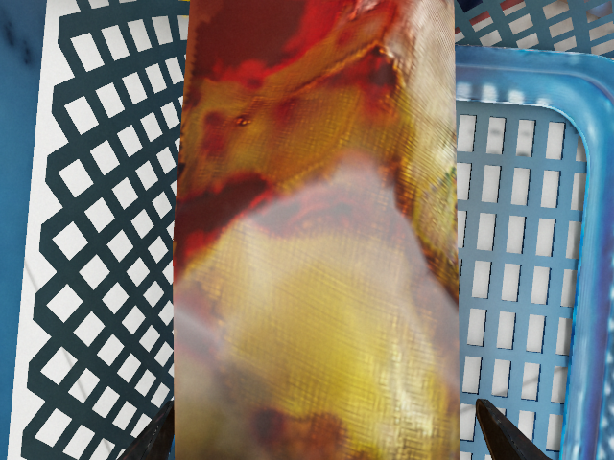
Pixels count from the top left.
The blue plastic basket at x=520, y=80 is how far from the camera?
Answer: 234 mm from the camera.
Give the depth of the spot at x=494, y=312 relative to the camera.
Answer: Somewhere near 240 mm.
Given 300 mm, is the spot at x=84, y=150 nearer the camera than that? Reply YES or NO.
Answer: YES.
Please determine how far apart the spot at x=84, y=150 and the blue plastic basket at x=520, y=80 are.
Answer: roughly 219 mm
